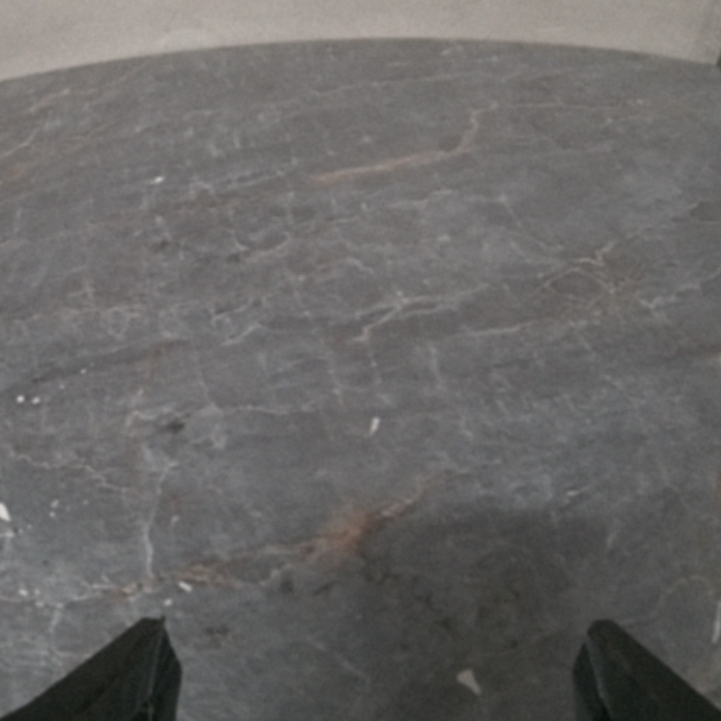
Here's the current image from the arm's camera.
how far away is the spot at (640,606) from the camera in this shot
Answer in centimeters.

15.1 cm

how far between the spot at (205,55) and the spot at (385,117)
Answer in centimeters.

16.1 cm

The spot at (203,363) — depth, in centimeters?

21.0 cm

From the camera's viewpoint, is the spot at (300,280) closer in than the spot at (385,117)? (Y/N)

Y

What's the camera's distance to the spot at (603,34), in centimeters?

38.0 cm

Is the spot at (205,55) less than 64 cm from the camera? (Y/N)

Y

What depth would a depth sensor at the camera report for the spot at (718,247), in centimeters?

23.5 cm

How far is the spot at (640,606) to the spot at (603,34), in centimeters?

41.3 cm

